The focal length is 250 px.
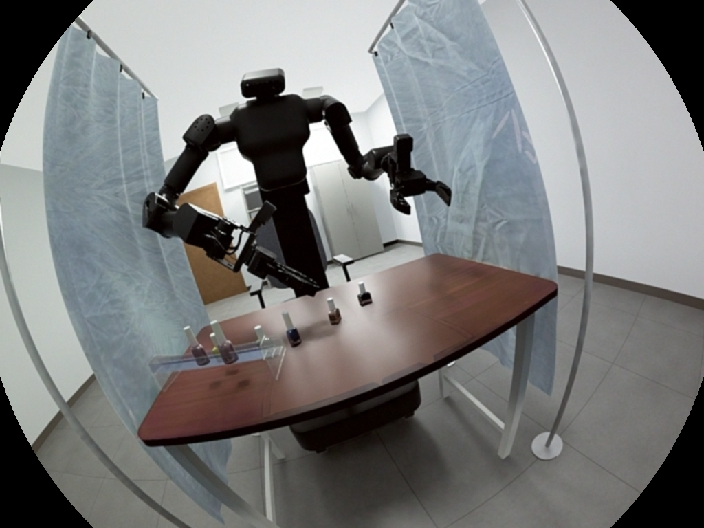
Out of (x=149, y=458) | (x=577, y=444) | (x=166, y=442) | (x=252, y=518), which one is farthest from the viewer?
(x=149, y=458)

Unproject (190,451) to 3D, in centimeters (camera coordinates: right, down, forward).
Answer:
(-36.2, 41.8, 37.7)

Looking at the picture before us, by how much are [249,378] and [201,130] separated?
73.5 centimetres

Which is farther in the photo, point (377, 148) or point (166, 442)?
point (377, 148)

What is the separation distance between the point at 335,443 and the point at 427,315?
72.6 centimetres

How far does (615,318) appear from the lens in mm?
1030

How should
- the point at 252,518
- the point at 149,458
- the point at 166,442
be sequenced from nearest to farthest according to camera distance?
the point at 166,442 < the point at 252,518 < the point at 149,458

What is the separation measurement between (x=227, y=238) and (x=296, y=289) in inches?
7.70

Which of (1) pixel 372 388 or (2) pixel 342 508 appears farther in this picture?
(2) pixel 342 508

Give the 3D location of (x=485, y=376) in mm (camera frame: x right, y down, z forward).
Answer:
(729, 613, 1163)

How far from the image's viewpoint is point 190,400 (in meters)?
0.407

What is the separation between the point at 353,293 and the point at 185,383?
572 mm

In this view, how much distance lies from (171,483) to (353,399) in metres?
1.380

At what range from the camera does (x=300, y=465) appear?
0.897 metres

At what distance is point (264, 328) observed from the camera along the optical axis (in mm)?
711

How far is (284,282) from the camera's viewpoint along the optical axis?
0.543m

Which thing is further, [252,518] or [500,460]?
[500,460]

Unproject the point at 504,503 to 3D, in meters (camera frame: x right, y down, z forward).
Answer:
(0.527, 0.830, 0.482)

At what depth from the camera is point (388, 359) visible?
439mm

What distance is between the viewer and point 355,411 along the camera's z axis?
0.879 metres

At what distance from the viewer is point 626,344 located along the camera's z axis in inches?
31.57

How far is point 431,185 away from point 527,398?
3.589ft

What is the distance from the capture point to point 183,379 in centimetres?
49.0
